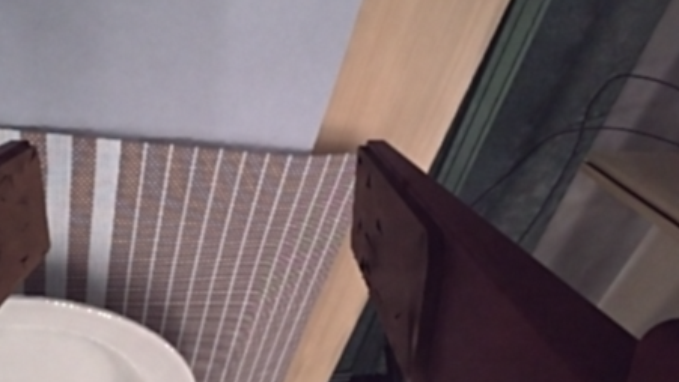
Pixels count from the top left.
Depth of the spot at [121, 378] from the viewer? 30.2 cm.
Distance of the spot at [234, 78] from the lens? 22.3 cm.
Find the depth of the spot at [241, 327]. 32.6 cm.
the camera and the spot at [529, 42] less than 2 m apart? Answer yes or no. Yes.
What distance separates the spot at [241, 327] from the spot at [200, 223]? 9.8 cm.
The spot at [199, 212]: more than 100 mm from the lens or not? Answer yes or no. Yes.
